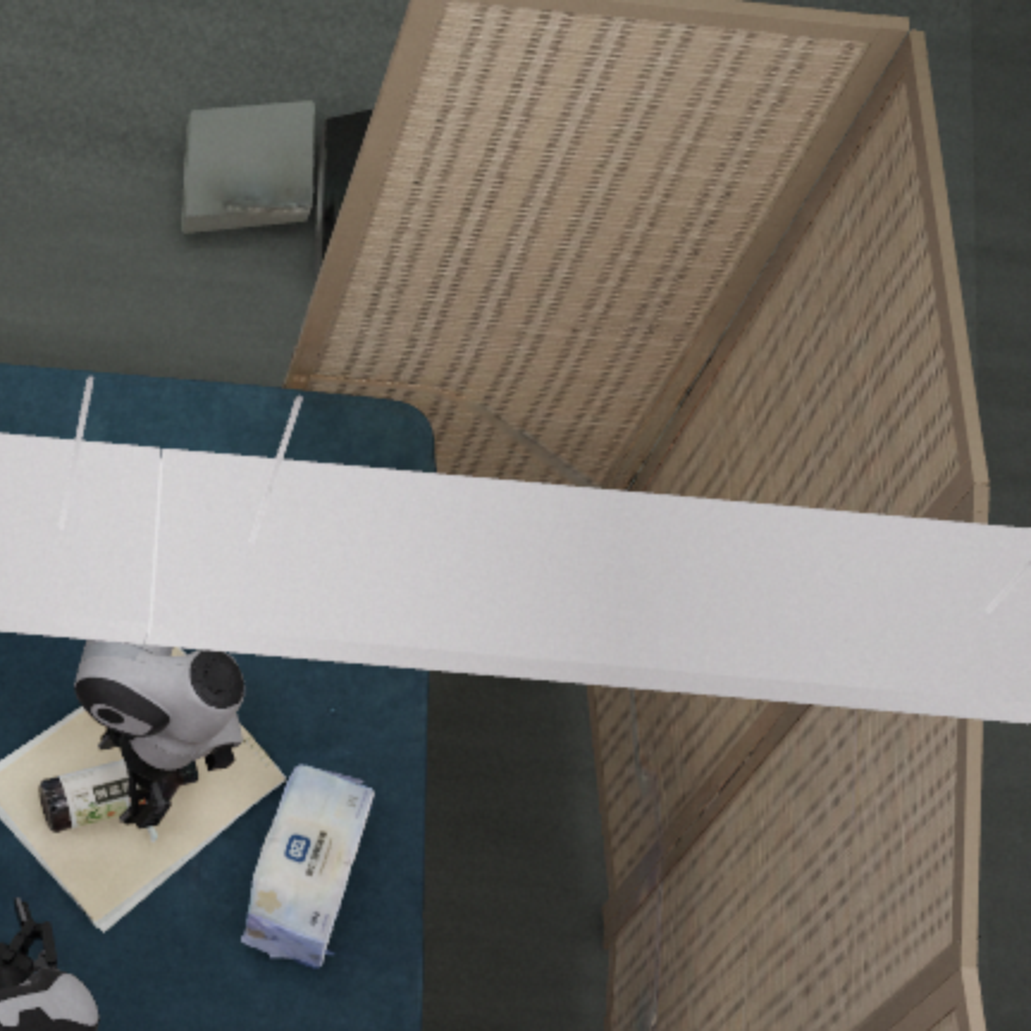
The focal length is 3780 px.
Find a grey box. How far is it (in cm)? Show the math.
Position in the image: (266, 156)
Endpoints: (184, 171), (312, 162)
Size in the image = √((312 − 184)² + (171 − 162)²) = 128 px
Actual size ≈ 19.2 cm
Depth = focal length × actual size / size in the image = 3780 × 19.2 / 128 = 567.0 cm
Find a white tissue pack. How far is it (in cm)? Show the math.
Position in the image: (289, 920)
Endpoints: (282, 956), (330, 771)
Size in the image = √((330 − 282)² + (956 − 771)²) = 191 px
Actual size ≈ 22.3 cm
Depth = focal length × actual size / size in the image = 3780 × 22.3 / 191 = 441.3 cm
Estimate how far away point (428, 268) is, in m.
4.451
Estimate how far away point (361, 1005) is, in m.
4.428
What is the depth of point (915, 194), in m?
3.835
